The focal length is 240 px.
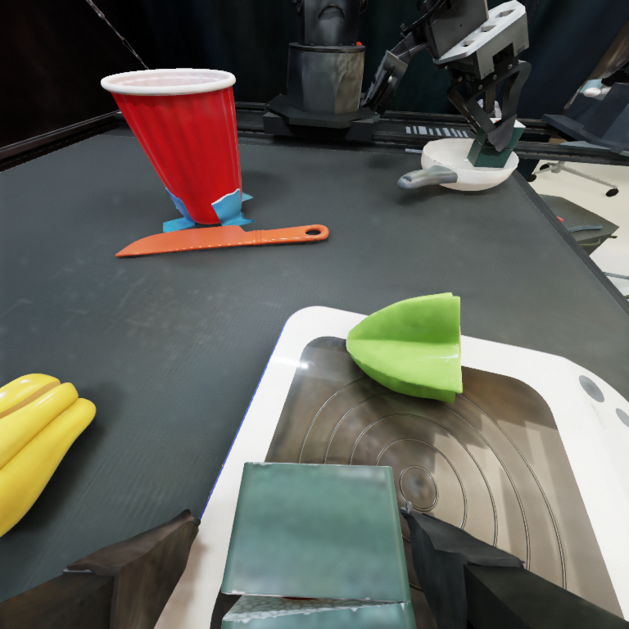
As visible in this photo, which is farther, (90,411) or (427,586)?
(90,411)

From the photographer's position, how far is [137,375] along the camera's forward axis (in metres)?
0.151

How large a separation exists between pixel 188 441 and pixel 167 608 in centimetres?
6.5

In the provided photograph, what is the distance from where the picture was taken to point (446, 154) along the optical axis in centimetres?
37.3

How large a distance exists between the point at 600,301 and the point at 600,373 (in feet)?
0.261

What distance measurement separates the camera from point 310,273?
8.44 inches

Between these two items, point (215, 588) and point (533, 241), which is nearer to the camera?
point (215, 588)

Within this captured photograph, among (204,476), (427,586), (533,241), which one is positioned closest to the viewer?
(427,586)

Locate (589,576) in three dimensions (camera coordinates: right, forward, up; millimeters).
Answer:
(84, 74, -80)

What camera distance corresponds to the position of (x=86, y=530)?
0.343ft

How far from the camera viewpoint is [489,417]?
0.342 feet

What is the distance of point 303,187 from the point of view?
0.328 metres

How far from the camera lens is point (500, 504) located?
0.085 m

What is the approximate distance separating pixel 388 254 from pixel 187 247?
191 millimetres

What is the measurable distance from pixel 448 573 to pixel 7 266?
13.89 inches

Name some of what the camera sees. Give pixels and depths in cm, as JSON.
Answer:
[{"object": "orange knife", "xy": [228, 235], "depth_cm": 24.4}, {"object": "red cup", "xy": [198, 100], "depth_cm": 18.2}, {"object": "green block", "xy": [307, 536], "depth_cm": 5.2}]

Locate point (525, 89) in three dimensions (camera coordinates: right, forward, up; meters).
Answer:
(0.442, 0.510, 0.471)

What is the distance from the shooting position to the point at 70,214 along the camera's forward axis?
27.3 cm
